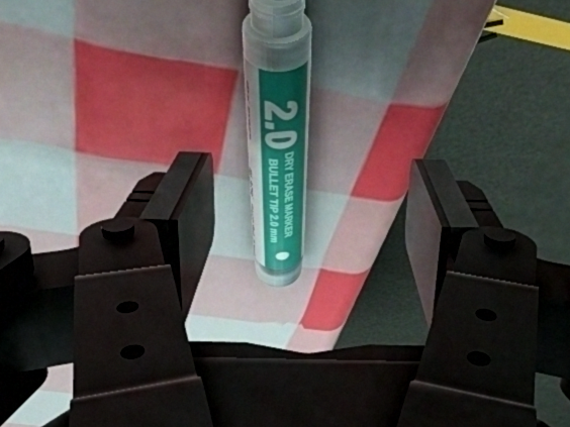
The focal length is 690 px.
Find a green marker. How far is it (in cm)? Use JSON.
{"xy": [283, 84], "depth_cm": 16.4}
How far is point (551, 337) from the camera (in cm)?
10.9
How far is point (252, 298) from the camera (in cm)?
26.0
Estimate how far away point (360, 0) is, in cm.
16.6
